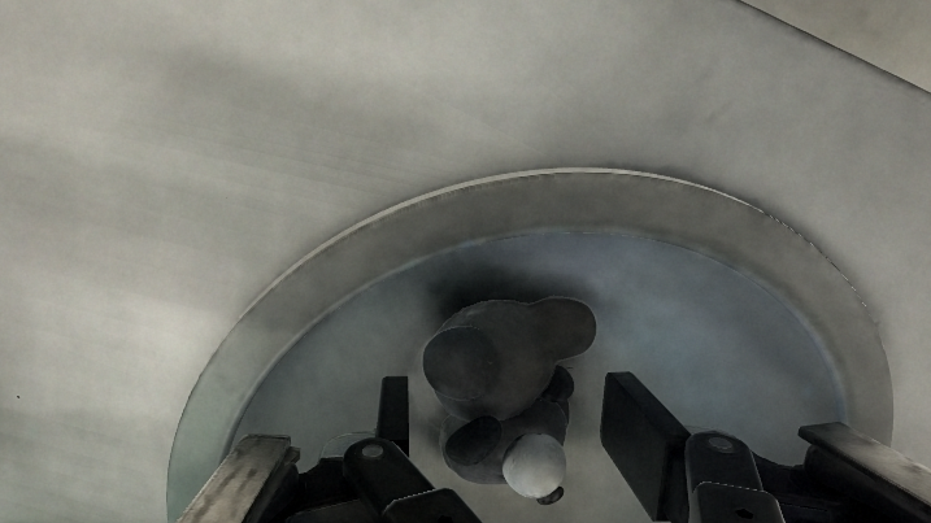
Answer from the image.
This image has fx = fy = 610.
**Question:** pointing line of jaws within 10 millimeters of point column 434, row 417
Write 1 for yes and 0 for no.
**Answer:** 0

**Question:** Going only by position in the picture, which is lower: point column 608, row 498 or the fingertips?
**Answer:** point column 608, row 498

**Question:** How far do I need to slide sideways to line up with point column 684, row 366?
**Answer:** right: 54 millimeters

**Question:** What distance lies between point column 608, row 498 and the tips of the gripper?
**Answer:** about 61 millimeters

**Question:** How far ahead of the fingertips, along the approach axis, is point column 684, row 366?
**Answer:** about 6 millimeters

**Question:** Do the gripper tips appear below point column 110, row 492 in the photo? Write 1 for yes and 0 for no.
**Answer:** 0

